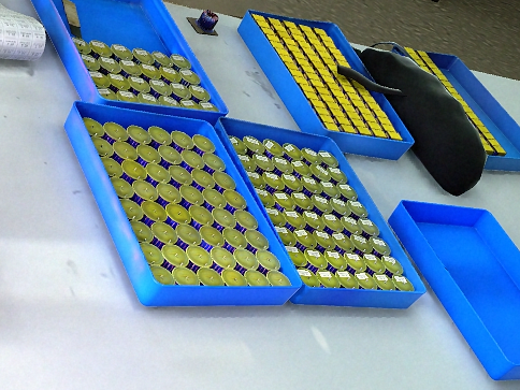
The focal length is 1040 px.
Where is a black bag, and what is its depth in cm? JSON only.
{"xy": [455, 155], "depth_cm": 174.0}
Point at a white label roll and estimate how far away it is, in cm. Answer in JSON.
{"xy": [16, 32], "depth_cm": 137.2}
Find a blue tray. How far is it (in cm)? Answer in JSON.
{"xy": [196, 294], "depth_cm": 119.3}
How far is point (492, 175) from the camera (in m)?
1.91
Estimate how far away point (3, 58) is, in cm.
140.2
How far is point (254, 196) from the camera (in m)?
1.39
